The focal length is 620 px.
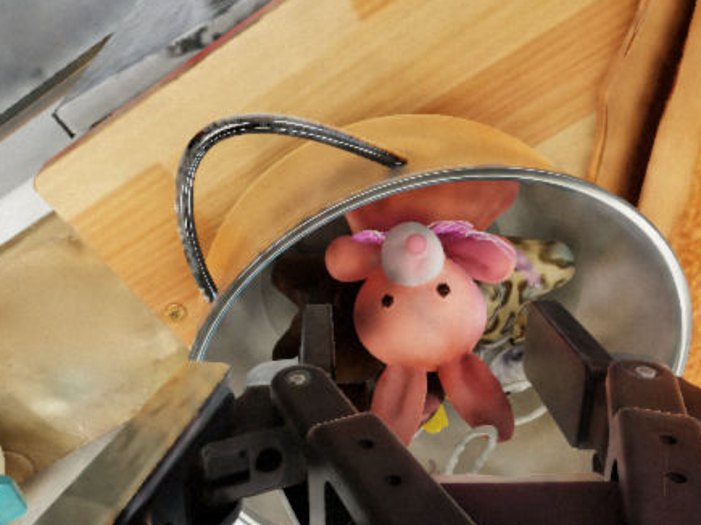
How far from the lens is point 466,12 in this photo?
17.6 centimetres

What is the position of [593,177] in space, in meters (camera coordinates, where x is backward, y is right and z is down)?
(-0.206, 0.076, -0.026)

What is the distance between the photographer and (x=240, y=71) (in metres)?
0.17

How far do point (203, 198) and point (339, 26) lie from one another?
64mm

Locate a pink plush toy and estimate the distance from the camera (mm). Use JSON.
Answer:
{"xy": [405, 261], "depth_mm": 153}

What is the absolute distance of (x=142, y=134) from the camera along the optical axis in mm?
176

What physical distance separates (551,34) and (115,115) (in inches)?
5.00

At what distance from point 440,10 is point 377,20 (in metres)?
0.02

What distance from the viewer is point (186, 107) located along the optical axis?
0.573ft

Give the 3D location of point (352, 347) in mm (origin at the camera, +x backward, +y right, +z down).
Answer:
(-175, 0, 24)

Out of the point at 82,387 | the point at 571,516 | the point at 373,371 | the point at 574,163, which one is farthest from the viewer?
the point at 82,387

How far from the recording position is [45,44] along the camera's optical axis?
0.68 m

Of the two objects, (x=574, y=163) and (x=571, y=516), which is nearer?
(x=571, y=516)

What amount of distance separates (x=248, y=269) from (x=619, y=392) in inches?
2.93

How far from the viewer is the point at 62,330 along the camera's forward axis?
1.018ft

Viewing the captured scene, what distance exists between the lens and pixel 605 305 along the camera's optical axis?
0.639ft

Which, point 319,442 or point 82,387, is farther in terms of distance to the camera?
point 82,387

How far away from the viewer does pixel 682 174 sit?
0.19 meters
